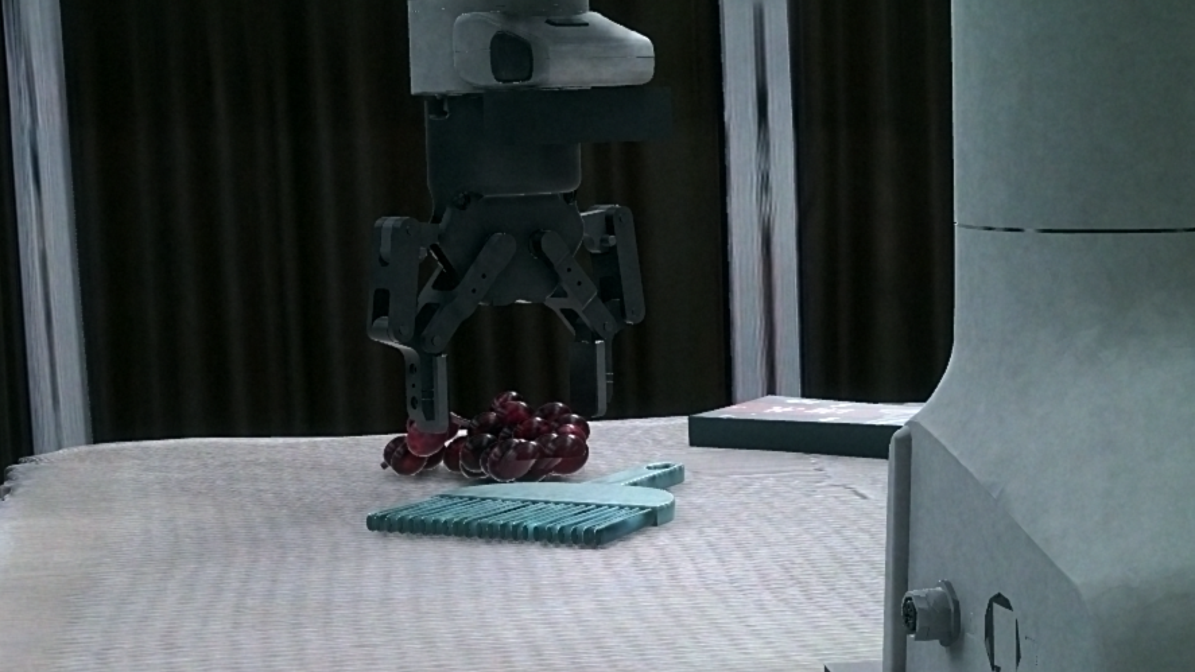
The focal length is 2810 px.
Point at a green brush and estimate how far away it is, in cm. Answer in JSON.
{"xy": [484, 511], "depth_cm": 124.1}
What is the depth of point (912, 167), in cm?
190.8
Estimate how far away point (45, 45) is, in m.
1.779
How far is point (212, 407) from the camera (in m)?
1.815
